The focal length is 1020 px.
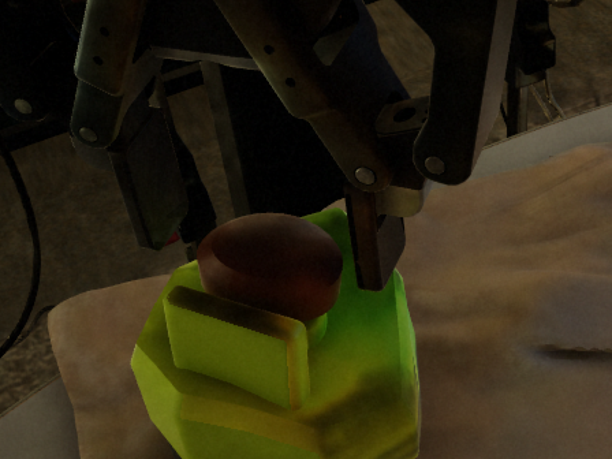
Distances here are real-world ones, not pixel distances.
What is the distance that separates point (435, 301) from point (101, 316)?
127 millimetres

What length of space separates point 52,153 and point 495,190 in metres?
1.405

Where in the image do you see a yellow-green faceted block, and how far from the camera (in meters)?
[279,395], 0.273 meters

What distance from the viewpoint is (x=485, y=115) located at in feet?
0.737

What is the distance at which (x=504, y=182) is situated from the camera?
431 mm

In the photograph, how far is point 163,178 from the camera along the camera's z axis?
0.954ft

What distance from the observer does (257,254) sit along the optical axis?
10.69 inches

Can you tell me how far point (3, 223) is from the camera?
5.282ft

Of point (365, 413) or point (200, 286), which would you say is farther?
point (200, 286)

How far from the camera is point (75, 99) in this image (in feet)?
0.850

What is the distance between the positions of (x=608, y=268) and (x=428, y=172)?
0.168 metres

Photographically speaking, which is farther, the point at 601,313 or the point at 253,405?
the point at 601,313

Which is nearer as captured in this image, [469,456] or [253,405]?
[253,405]

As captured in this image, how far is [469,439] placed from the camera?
329 mm

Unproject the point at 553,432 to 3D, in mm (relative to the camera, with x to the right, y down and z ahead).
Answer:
(80, 66, 329)

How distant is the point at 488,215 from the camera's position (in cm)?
41.7

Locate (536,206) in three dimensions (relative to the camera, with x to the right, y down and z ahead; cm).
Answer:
(9.3, -0.9, 41.1)

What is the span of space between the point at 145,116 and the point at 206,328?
60 mm
